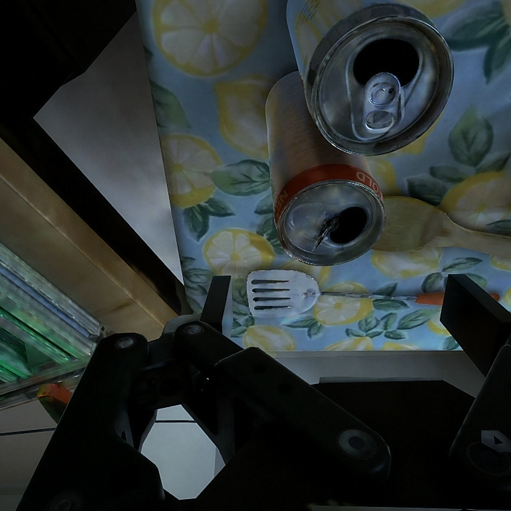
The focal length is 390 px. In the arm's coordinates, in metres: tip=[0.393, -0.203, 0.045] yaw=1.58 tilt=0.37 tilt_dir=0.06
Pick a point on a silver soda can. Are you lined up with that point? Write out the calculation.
Silver soda can: at (383, 69)
Spot straight below the gripper: (321, 223)
Gap right in the picture ~ 0.023 m
Gap up in the picture ~ 0.068 m
Picture right, in the arm's axes = (cos(yaw), sin(yaw)) = (cos(1.58), sin(1.58)) = (-0.009, 1.000)
Picture up, in the arm's axes = (-sin(yaw), cos(yaw)) = (-1.000, -0.009)
Move = gap right * picture right + gap up * picture up = 0.023 * (-0.009, 1.000) + 0.068 * (-1.000, -0.009) = (-0.068, 0.022) m
Target = tip + move = (0.393, -0.203) + (-0.068, 0.022) = (0.325, -0.181) m
Distance to move = sqrt((-0.068)**2 + 0.022**2) = 0.071 m
Lined up (within 0.02 m)? 0.071 >= 0.02, so no
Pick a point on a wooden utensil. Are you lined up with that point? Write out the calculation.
Wooden utensil: at (408, 215)
Spot straight below the gripper: (321, 223)
Gap right in the picture ~ 0.112 m
Gap up in the picture ~ -0.110 m (as if seen from straight overhead; perspective puts the point's pixel above the landing spot)
Picture right, in the arm's axes = (cos(yaw), sin(yaw)) = (cos(1.58), sin(1.58)) = (-0.009, 1.000)
Picture up, in the arm's axes = (-sin(yaw), cos(yaw)) = (-1.000, -0.009)
Move = gap right * picture right + gap up * picture up = 0.112 * (-0.009, 1.000) + (-0.110) * (-1.000, -0.009) = (0.109, 0.113) m
Target = tip + move = (0.393, -0.203) + (0.109, 0.113) = (0.502, -0.090) m
Distance to move = sqrt(0.109**2 + 0.113**2) = 0.157 m
Lined up (within 0.02 m)? 0.157 >= 0.02, so no
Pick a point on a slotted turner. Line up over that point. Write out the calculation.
Slotted turner: at (303, 283)
Spot straight below the gripper: (321, 223)
Gap right in the picture ~ 0.016 m (as if seen from straight overhead; perspective puts the point's pixel left of the landing spot)
Gap up in the picture ~ -0.203 m
Picture right, in the arm's axes = (cos(yaw), sin(yaw)) = (cos(1.58), sin(1.58)) = (-0.009, 1.000)
Picture up, in the arm's axes = (-sin(yaw), cos(yaw)) = (-1.000, -0.009)
Move = gap right * picture right + gap up * picture up = 0.016 * (-0.009, 1.000) + (-0.203) * (-1.000, -0.009) = (0.203, 0.018) m
Target = tip + move = (0.393, -0.203) + (0.203, 0.018) = (0.596, -0.185) m
Distance to move = sqrt(0.203**2 + 0.018**2) = 0.204 m
Lined up to begin with (within 0.02 m)? 0.204 >= 0.02, so no
